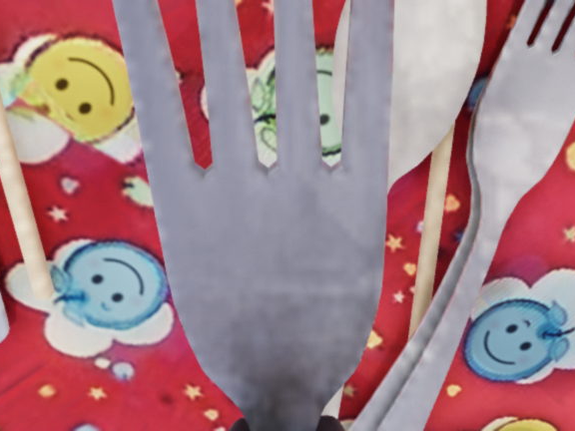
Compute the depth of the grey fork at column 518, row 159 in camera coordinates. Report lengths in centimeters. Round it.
18 centimetres

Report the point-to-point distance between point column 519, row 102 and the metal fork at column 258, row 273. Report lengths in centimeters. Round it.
11 centimetres

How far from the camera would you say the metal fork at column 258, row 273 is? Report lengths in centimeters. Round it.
8 centimetres

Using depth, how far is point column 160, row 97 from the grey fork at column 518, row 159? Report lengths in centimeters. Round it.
13 centimetres

